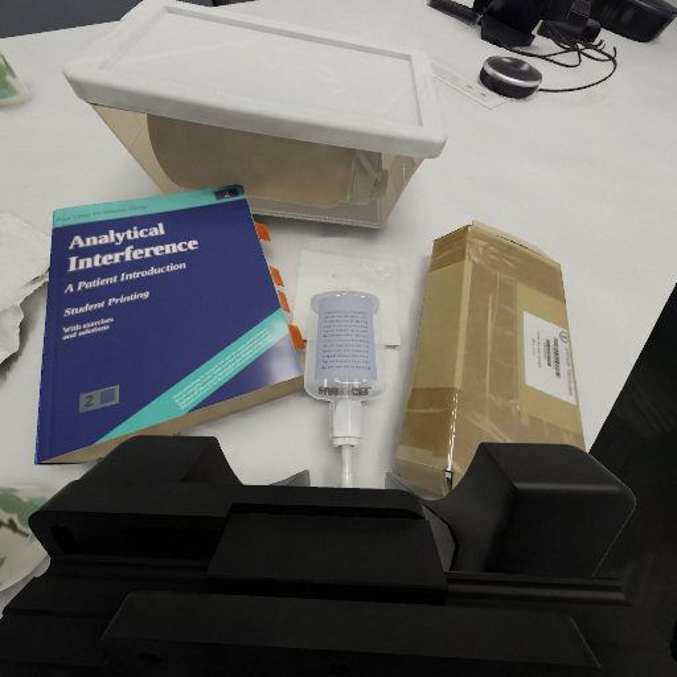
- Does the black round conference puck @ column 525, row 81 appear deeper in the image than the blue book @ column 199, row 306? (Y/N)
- Y
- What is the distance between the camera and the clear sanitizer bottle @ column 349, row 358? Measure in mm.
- 206 millimetres
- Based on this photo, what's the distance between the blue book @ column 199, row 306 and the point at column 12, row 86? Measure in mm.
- 510 millimetres
